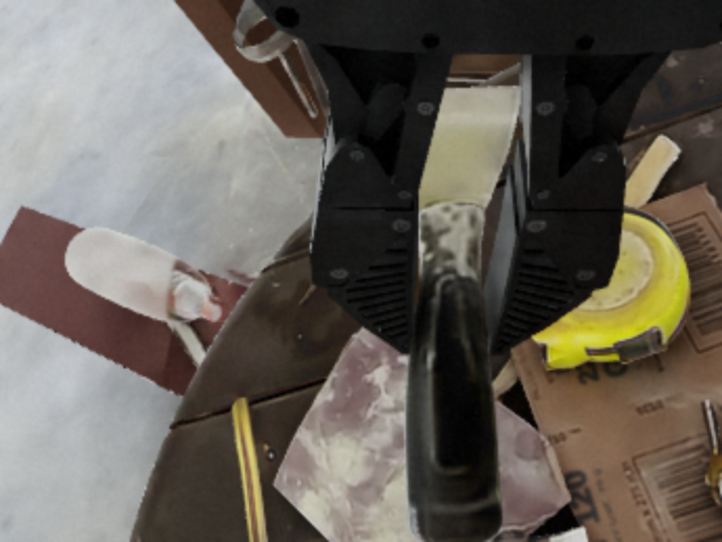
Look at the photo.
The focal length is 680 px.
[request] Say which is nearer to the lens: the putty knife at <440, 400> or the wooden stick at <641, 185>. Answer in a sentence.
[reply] That would be the putty knife.
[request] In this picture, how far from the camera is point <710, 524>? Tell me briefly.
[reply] 292 millimeters from the camera.
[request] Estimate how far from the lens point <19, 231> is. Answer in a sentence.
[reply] The camera is 1151 millimeters from point <19, 231>.
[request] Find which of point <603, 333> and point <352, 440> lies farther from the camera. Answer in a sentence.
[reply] I think point <352, 440>.
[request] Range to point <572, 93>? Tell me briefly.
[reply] Depth: 138 millimeters.
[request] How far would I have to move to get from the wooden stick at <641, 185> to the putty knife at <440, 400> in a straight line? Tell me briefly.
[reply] Around 251 millimeters.
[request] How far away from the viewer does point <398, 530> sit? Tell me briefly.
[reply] Roughly 345 millimeters.
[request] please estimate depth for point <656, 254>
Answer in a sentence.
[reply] The camera is 326 millimeters from point <656, 254>.
